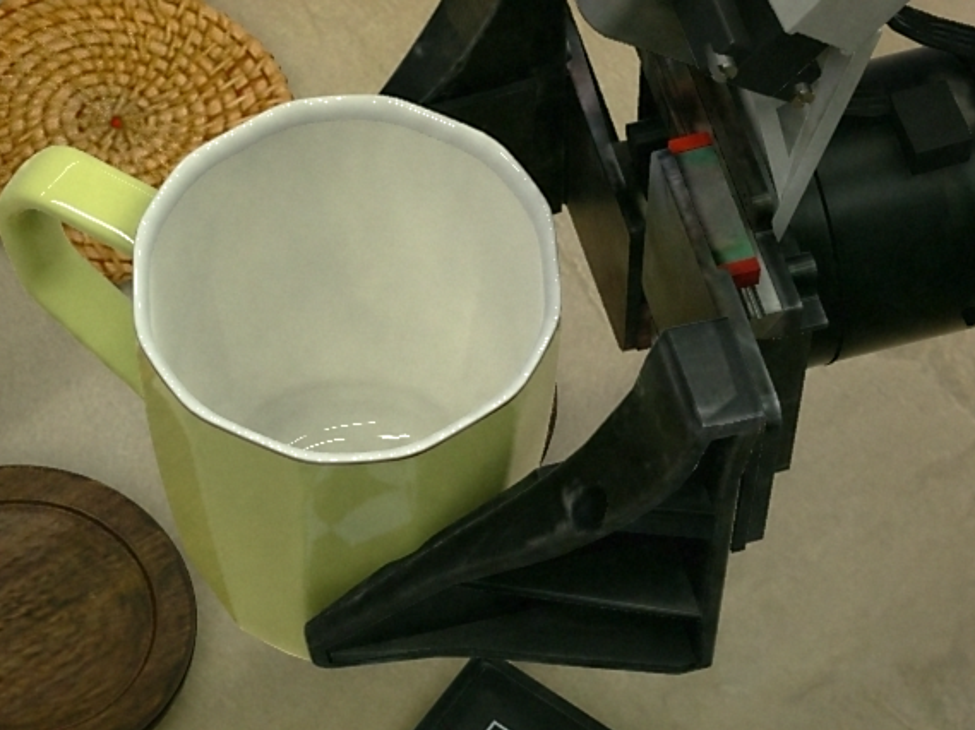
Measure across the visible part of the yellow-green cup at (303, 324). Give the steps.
True size ≈ 8.8 cm
Edge pixels: (147, 421), (534, 183)
Size in the image = √((534 - 147)² + (421 - 183)²) = 454 px
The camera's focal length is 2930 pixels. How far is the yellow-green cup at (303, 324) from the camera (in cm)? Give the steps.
Distance = focal length × true size / size in the image = 2930 × 8.8 / 454 = 56.8 cm
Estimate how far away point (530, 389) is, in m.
0.550
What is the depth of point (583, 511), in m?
0.543
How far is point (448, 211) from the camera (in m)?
0.595
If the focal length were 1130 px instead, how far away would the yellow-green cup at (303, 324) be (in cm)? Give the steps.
Distance = focal length × true size / size in the image = 1130 × 8.8 / 454 = 21.9 cm
